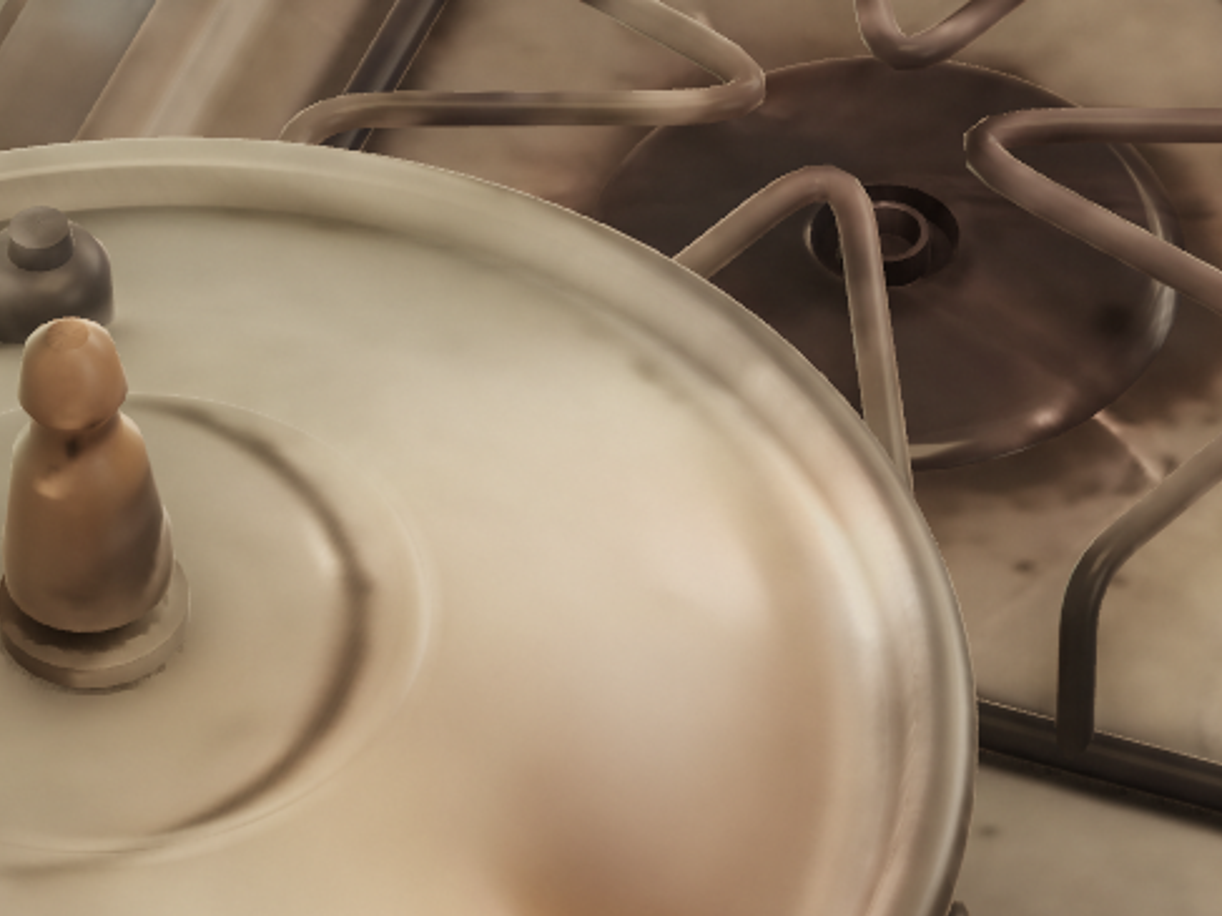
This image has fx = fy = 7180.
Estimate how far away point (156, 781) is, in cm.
101.3
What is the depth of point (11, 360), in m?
1.080
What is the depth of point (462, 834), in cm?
101.1
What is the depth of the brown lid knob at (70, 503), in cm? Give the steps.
Real span ~ 2.2 cm
Endpoints: (8, 503), (163, 503)
Span in pixels = 163 - 8 = 155 px
Depth = focal length * real span / span in pixels = 7180 * 2.2 / 155 = 101.9 cm
